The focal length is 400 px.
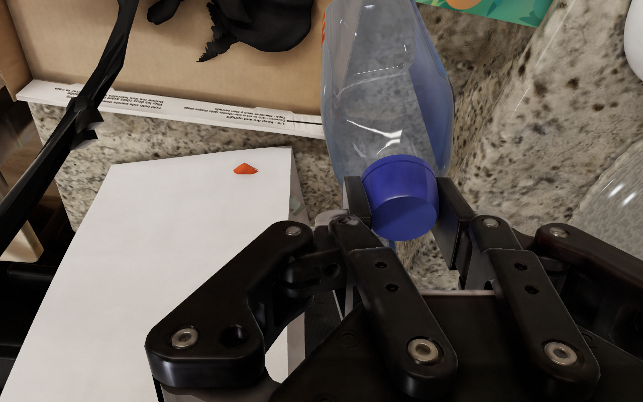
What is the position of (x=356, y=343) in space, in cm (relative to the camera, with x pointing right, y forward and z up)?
(0.7, 8.4, -3.0)

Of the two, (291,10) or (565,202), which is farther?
(565,202)

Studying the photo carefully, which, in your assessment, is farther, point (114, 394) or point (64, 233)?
point (64, 233)

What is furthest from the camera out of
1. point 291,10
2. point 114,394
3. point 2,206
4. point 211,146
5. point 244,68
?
point 211,146

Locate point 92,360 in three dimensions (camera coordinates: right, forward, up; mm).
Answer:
(-186, 330, -130)

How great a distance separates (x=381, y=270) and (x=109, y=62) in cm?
7.9

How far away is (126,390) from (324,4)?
0.37 metres

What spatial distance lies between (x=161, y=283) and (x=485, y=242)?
0.33 metres

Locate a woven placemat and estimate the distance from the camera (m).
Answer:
(632, 152), 0.348 m

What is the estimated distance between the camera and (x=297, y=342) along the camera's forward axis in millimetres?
442

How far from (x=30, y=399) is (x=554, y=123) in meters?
0.47

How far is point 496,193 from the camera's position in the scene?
0.39 metres

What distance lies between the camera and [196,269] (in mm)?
384

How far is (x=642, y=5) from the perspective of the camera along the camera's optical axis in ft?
0.84

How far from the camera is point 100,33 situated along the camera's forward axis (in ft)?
1.29

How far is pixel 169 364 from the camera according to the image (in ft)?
0.25

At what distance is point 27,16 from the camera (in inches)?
15.08

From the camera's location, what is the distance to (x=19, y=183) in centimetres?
7.7
